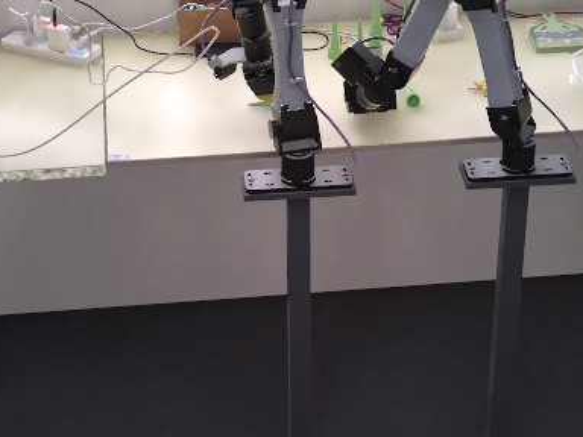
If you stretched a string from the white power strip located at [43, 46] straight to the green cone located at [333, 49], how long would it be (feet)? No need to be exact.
2ft
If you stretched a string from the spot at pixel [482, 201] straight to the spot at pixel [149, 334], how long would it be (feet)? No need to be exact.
3ft
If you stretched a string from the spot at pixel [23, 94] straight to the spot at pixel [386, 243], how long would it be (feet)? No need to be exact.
3ft
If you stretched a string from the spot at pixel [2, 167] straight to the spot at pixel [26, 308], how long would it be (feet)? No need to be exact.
3ft
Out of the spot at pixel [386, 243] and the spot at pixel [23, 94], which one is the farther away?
the spot at pixel [386, 243]
